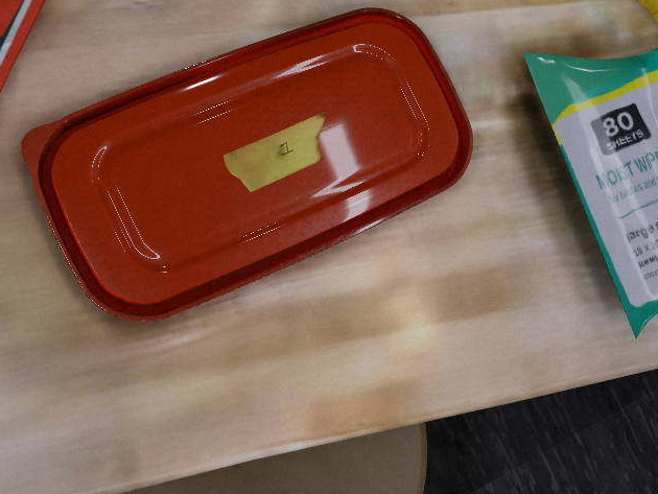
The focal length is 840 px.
Judging from the image, how far is the spot at 350,353 from the spot at 448,259? Give it in cm. A rough figure will do.
=> roughly 8 cm
I need the actual distance from the spot at 616,260 to the spot at 388,167, not the on-screen one. Give it in cm. A rough figure will do.
=> roughly 14 cm
Measure the straight-line distance from the spot at 151,400 to the spot at 393,87. Give it in cm. A rough figure will do.
=> roughly 22 cm
